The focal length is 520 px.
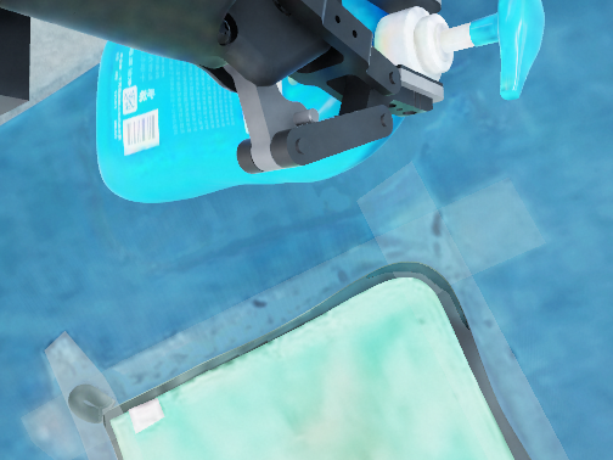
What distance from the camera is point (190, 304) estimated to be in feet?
1.354

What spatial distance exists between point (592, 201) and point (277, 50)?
0.261m

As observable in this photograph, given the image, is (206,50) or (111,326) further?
(111,326)

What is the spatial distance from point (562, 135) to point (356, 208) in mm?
148

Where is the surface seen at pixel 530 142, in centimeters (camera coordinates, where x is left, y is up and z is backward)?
(-15.2, 5.9, -34.1)

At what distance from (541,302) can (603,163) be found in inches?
3.93

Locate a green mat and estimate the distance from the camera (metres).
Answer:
(372, 411), 0.363 metres

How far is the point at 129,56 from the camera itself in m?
0.341

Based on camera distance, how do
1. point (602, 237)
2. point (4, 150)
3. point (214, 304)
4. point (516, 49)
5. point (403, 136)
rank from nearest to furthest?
1. point (516, 49)
2. point (602, 237)
3. point (403, 136)
4. point (214, 304)
5. point (4, 150)

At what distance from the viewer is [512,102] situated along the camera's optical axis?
346mm

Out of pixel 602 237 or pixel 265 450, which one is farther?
pixel 265 450

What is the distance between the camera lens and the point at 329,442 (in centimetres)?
37.2

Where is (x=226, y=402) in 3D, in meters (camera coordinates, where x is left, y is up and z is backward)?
(0.058, -0.128, -0.396)

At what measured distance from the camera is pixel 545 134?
338 mm

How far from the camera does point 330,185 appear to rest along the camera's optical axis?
383mm

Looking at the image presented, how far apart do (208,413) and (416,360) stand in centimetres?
16.2

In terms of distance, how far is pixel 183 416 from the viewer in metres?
0.406

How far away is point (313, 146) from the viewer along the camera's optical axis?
0.549ft
